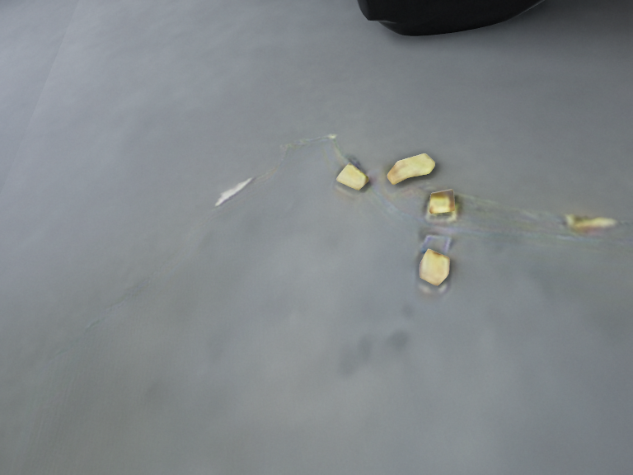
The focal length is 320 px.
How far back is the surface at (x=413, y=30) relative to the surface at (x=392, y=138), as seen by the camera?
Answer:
The gap is 7.8 cm.
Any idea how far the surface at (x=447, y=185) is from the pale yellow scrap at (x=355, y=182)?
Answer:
Roughly 9.8 cm.
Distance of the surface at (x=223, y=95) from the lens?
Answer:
I'd say 52.0 cm.
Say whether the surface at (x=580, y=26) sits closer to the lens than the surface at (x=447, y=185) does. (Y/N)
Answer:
N
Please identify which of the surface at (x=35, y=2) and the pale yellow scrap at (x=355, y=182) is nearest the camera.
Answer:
I'd say the pale yellow scrap at (x=355, y=182).
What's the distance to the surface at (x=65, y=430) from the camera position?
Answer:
Close to 30.4 cm.
